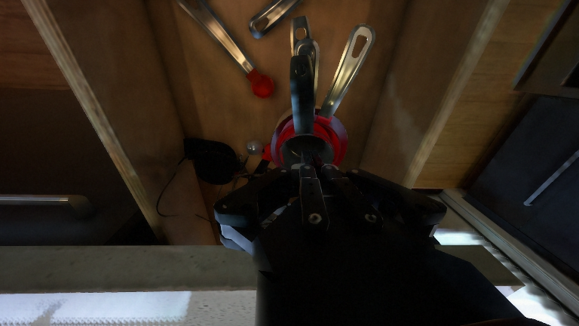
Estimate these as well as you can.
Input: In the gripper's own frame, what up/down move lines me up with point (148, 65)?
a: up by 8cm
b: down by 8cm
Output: a
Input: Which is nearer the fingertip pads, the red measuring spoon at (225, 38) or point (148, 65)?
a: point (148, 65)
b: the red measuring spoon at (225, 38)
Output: b
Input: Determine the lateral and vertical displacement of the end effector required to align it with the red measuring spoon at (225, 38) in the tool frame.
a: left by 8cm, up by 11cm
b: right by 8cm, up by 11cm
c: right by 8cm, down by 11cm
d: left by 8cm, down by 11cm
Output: a
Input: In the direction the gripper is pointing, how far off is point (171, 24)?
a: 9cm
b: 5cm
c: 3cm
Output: b
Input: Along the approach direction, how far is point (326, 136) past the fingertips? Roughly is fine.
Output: 1cm.
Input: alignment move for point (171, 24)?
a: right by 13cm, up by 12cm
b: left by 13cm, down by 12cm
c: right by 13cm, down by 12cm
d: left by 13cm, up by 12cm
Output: d
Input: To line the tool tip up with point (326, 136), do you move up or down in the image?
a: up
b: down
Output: a
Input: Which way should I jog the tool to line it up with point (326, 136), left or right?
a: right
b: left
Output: a
